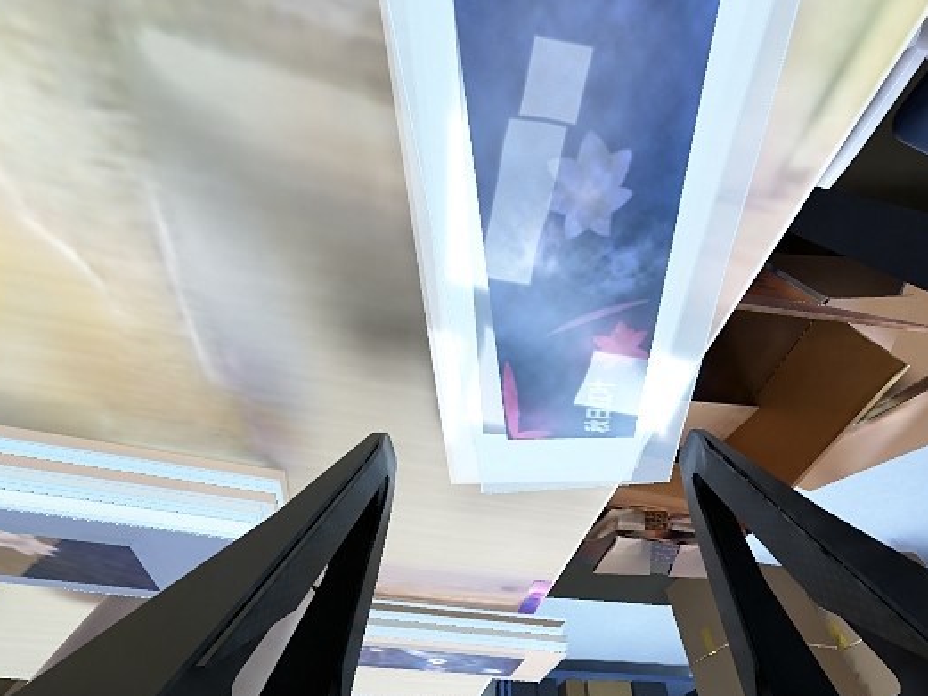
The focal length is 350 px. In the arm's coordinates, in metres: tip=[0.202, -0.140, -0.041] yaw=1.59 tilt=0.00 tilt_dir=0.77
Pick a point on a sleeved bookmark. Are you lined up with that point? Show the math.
Sleeved bookmark: pixel (458, 447)
Spot straight below the gripper: (537, 402)
Offset right in the image ≈ -0.031 m
Offset up in the image ≈ -0.028 m
Image right, in the arm's axes = (cos(yaw), sin(yaw)) = (cos(1.59), sin(1.59)) = (-0.019, 1.000)
Image up, in the arm's axes = (-sin(yaw), cos(yaw)) = (-1.000, -0.019)
Move = offset right × image right + offset up × image up = -0.031 × (-0.019, 1.000) + (-0.028) × (-1.000, -0.019) = (0.029, -0.030) m
Goal = tip + move = (0.202, -0.140) + (0.029, -0.030) = (0.231, -0.170) m
Distance to move = √(0.029² + (-0.030)²) = 0.042 m
Lined up (within 0.02 m)? 0.042 ≥ 0.02, so no
